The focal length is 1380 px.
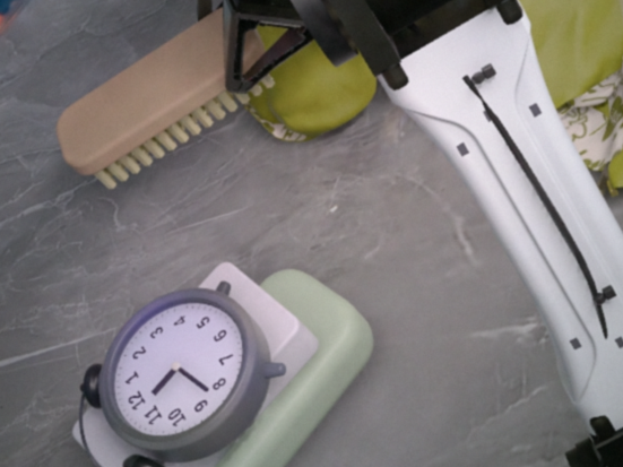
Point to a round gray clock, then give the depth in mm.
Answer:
(185,401), 794 mm

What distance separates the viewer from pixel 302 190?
95.9 centimetres

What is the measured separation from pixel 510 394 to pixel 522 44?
332mm

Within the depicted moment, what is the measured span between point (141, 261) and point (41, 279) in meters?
0.086

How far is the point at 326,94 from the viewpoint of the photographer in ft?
3.119

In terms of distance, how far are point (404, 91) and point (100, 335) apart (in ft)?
1.595

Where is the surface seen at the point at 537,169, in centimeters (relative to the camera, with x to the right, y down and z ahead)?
(9.1, -2.6, 55.6)

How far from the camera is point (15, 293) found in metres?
1.025

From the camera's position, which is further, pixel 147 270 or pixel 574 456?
pixel 147 270

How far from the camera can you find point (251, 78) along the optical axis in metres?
0.862

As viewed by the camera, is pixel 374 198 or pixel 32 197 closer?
pixel 374 198

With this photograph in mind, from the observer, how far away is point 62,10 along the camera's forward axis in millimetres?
1158

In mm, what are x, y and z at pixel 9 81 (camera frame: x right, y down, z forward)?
(-251, -126, 1142)

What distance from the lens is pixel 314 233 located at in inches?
36.90

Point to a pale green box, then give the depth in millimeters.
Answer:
(340, 363), 844 millimeters

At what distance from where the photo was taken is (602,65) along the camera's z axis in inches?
34.40

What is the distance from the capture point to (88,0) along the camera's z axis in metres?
1.150

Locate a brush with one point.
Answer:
(150,85)

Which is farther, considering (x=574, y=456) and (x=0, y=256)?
(x=0, y=256)
